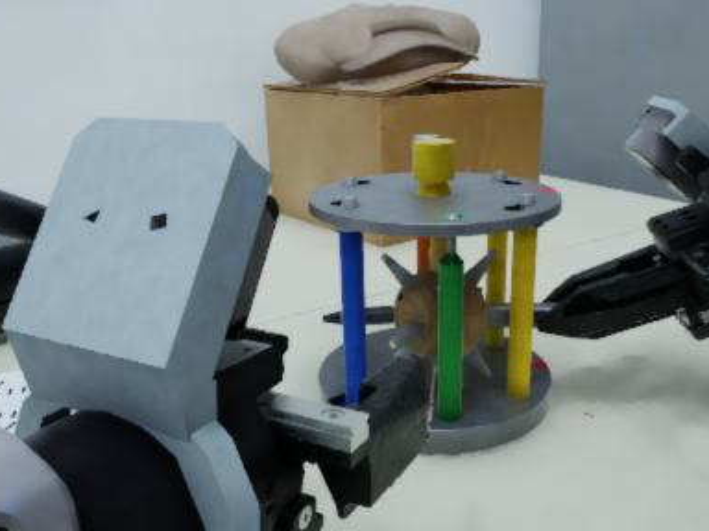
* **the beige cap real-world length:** 0.228m
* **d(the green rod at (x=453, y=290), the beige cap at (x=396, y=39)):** 0.463m
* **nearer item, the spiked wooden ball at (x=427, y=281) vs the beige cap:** the spiked wooden ball
